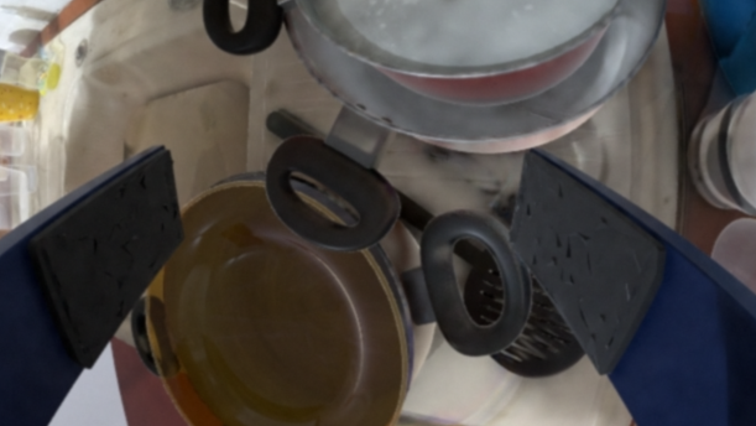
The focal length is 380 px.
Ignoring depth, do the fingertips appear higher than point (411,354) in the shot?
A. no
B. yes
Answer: B
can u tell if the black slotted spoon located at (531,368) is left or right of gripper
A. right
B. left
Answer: A
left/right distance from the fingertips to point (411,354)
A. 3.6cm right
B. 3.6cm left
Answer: A
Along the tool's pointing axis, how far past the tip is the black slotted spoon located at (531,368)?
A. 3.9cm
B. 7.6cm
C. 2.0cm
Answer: B
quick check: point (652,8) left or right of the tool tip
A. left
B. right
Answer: B
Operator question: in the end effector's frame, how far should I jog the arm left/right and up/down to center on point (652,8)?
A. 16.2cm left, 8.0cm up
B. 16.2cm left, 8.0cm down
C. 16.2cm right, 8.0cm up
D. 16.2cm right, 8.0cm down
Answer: C
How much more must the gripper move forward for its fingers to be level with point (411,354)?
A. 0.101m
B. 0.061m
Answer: B
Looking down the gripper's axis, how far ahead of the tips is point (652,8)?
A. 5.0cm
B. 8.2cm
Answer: B
